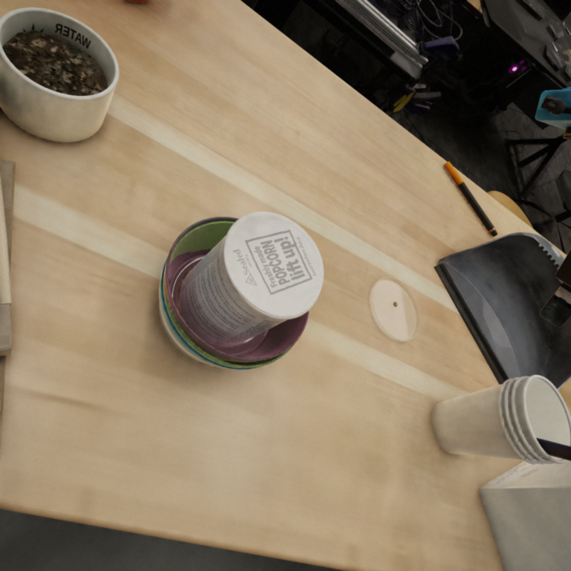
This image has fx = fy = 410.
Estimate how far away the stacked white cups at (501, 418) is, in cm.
39.9
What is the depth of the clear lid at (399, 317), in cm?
47.6
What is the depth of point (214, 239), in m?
0.342
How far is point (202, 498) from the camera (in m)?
0.300
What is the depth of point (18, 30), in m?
0.306
